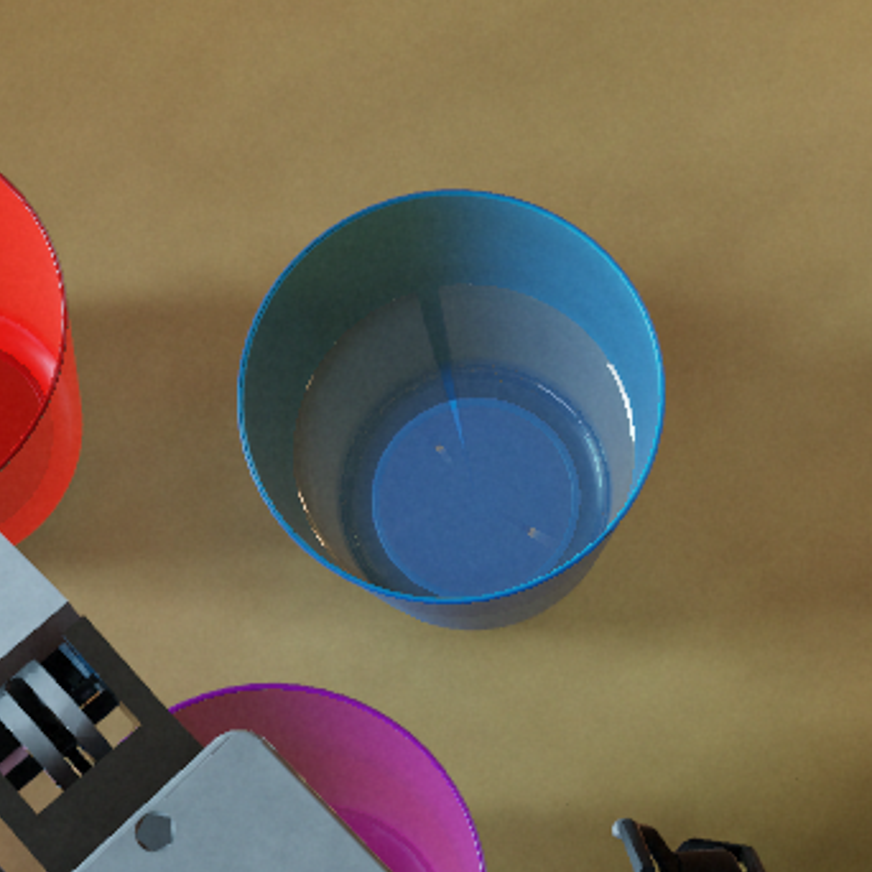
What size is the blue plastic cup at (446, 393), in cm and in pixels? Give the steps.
Physical span ≈ 8.3 cm
Edges: (270, 288), (631, 505)
Span in the image = √((631 - 270)² + (505 - 288)²) = 421 px
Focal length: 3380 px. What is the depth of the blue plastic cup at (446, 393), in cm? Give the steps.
Depth = focal length × physical span / span in the image = 3380 × 8.3 / 421 = 66.6 cm
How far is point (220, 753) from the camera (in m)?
0.453
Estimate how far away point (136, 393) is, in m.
0.702
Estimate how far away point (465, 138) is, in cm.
71.3
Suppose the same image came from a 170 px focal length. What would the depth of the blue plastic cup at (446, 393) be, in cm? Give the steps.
Depth = focal length × physical span / span in the image = 170 × 8.3 / 421 = 3.4 cm
